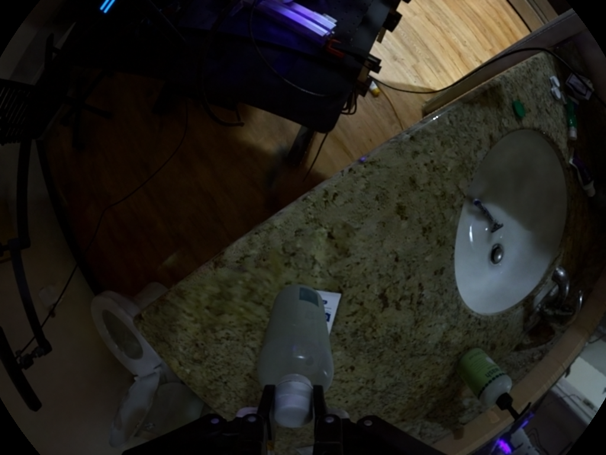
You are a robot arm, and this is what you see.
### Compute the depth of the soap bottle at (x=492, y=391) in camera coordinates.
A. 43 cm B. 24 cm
B. 24 cm

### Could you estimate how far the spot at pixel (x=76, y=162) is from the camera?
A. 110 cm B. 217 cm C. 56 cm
A. 110 cm

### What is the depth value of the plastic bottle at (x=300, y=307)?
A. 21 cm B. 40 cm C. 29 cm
A. 21 cm

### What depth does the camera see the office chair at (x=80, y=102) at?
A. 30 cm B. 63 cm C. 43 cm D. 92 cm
D. 92 cm

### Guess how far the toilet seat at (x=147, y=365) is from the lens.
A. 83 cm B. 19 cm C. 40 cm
A. 83 cm

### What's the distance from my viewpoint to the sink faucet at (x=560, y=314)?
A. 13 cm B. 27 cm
B. 27 cm

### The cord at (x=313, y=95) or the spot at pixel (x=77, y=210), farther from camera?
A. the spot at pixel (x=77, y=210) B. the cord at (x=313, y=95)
A. the spot at pixel (x=77, y=210)

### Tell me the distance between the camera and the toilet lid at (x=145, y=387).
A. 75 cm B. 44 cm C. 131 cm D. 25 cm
A. 75 cm

